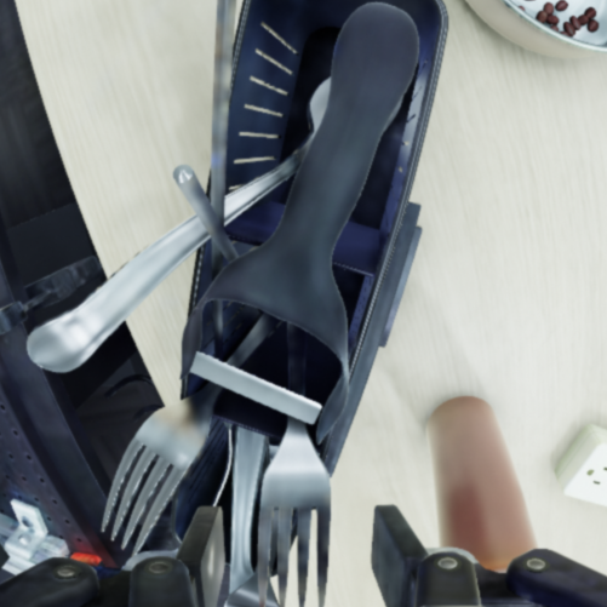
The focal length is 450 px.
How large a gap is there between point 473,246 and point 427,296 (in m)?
0.04

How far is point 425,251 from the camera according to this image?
9.61 inches

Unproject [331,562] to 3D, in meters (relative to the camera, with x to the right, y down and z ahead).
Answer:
(0.026, 0.223, 0.342)

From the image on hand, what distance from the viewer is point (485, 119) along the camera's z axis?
214mm

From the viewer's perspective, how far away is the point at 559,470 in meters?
0.27

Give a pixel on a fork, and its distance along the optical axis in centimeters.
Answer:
[297, 458], 15.7 centimeters

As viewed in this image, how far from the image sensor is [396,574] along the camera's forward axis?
90 millimetres

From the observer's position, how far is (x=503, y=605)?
6.8 centimetres

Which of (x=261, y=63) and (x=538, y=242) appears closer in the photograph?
(x=261, y=63)

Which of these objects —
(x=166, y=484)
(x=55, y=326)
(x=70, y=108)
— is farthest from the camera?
(x=70, y=108)

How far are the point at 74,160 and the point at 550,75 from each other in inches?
11.37

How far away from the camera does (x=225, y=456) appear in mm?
267

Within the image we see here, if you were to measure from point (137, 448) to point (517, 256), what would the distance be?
0.22 meters

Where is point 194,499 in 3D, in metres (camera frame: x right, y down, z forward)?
(-0.058, 0.105, 0.220)

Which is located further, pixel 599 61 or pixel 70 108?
pixel 70 108

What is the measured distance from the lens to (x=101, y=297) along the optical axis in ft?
0.39

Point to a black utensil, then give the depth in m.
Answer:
(333, 165), 0.116 m

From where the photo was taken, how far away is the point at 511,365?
25.8 cm

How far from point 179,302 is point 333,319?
17.0cm
